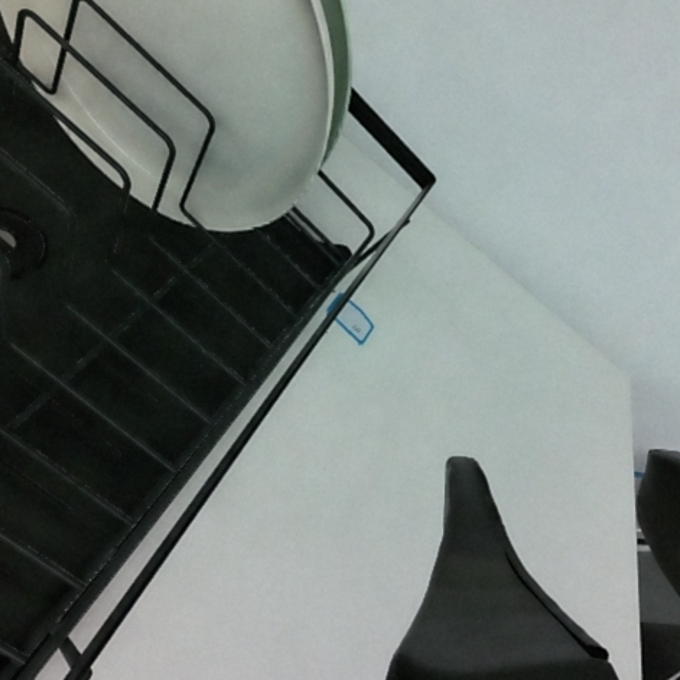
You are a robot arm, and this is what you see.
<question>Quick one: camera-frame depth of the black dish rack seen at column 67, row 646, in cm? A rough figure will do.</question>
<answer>Its depth is about 17 centimetres.</answer>
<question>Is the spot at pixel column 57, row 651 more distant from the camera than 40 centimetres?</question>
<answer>nope</answer>
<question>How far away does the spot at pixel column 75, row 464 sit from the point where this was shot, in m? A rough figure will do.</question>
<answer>About 0.25 metres.</answer>
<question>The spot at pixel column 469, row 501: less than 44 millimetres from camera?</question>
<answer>nope</answer>
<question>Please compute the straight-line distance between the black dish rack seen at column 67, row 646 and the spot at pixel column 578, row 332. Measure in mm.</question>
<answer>The distance is about 534 millimetres.</answer>
